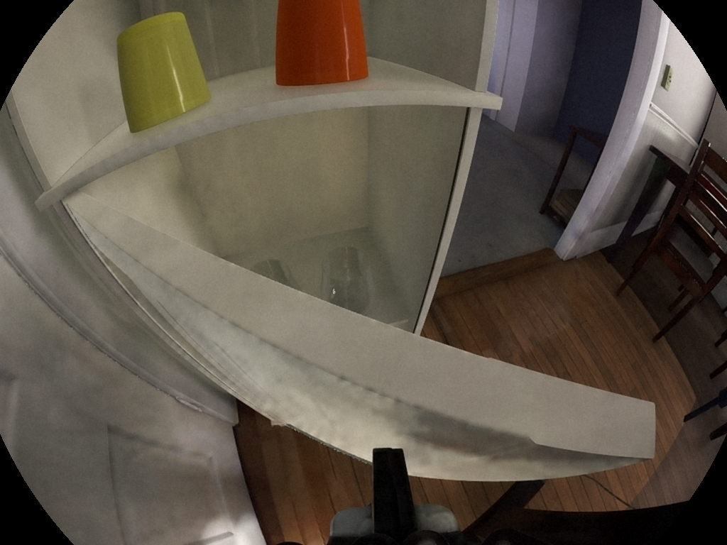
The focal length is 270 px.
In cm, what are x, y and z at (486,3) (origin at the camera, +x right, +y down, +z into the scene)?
(8.6, -18.8, 11.1)

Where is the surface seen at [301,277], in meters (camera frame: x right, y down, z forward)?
(-0.121, 0.009, 0.526)

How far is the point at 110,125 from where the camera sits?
0.179 m

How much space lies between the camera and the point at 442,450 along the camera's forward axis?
0.081m

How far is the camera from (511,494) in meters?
0.493

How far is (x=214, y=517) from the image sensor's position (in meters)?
0.362

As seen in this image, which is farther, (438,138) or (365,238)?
(365,238)

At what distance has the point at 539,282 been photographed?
1115 millimetres

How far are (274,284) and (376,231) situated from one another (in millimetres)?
503

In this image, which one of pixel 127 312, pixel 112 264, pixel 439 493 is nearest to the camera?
pixel 112 264

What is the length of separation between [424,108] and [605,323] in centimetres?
136.0

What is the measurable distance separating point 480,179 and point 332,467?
6.002 ft

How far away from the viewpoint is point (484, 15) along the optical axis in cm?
11.8

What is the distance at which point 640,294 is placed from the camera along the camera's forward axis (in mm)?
1036

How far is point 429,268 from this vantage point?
0.335m

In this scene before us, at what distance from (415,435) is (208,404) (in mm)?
753

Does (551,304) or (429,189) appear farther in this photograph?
(551,304)
